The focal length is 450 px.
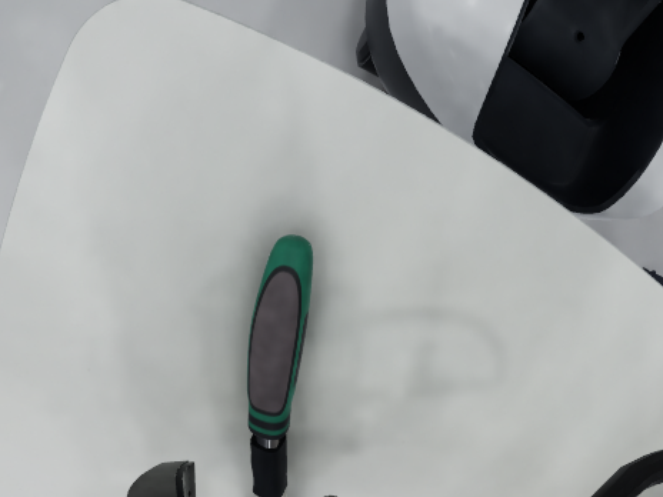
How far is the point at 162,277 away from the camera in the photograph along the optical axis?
0.563 feet

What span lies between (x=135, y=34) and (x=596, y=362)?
0.29m

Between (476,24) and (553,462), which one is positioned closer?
(553,462)

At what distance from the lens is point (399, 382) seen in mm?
206

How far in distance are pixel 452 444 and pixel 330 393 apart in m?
0.08

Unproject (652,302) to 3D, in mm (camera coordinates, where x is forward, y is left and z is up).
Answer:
(231, -200, -33)

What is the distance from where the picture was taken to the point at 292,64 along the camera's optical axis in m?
0.16

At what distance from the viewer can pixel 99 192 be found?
15.8 centimetres

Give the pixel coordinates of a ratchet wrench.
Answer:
(267,446)

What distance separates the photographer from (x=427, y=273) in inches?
7.61

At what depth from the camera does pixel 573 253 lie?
0.21 metres

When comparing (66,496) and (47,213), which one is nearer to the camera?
(47,213)

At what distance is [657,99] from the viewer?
0.54 m

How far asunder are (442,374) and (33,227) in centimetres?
19.6

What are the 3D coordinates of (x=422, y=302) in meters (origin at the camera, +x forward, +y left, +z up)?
(0.197, -0.040, -0.023)

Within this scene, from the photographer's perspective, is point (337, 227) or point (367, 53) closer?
point (337, 227)

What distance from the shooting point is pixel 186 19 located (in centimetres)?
14.7

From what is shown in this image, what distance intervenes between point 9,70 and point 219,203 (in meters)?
0.78
